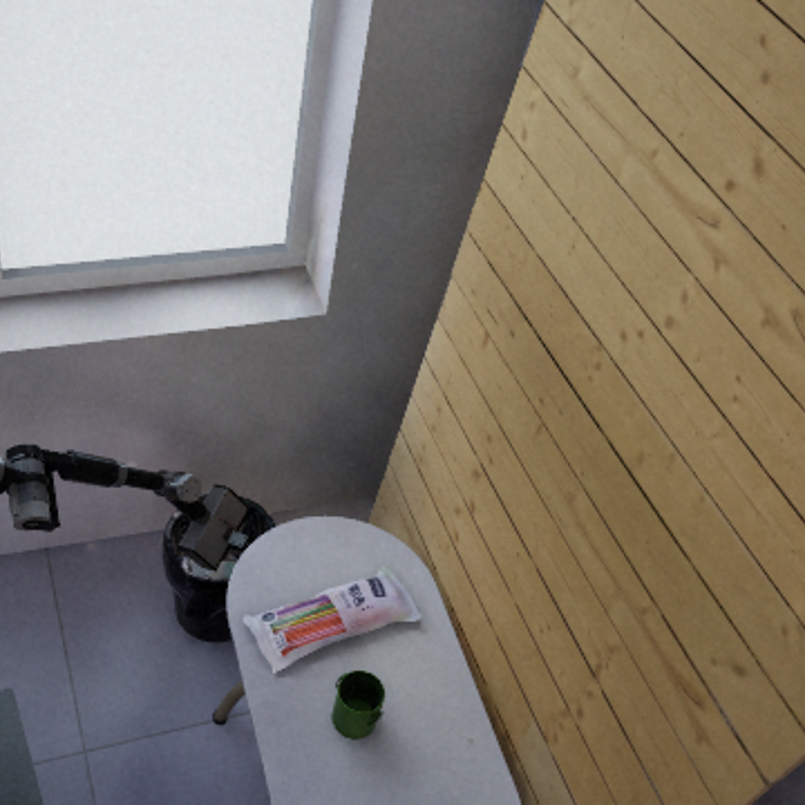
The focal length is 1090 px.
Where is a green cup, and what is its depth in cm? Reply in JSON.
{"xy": [354, 716], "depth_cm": 174.8}
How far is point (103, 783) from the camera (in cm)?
213.7
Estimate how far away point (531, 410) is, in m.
1.682
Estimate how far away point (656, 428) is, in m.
1.403
